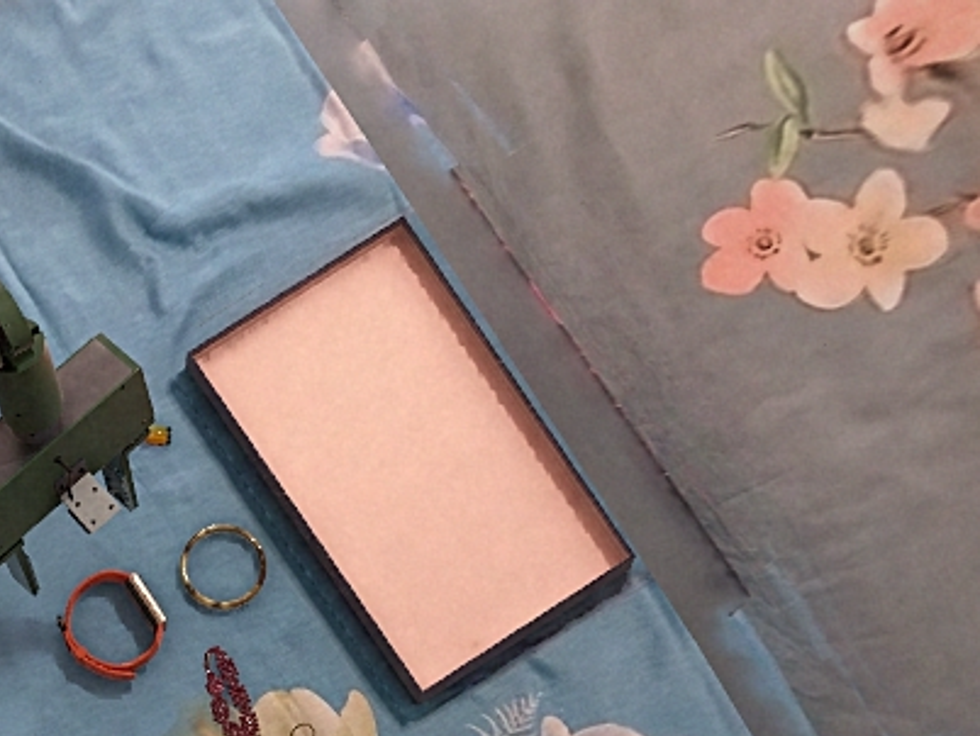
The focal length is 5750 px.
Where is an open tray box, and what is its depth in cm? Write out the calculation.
Pixel: (459, 454)
Endpoints: (292, 287), (528, 633)
Size in pixels = sqrt((528 - 292)^2 + (633 - 287)^2) = 419 px
Actual size: about 30.9 cm
Depth = focal length * actual size / size in pixels = 5750 * 30.9 / 419 = 424.0 cm
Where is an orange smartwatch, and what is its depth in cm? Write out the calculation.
Pixel: (147, 612)
Endpoints: (75, 587), (148, 660)
Size in pixels = sqrt((148 - 75)^2 + (660 - 587)^2) = 103 px
Actual size: about 7.5 cm
Depth = focal length * actual size / size in pixels = 5750 * 7.5 / 103 = 418.7 cm
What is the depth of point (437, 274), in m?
4.17
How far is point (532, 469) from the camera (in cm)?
415.7
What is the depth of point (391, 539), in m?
4.15
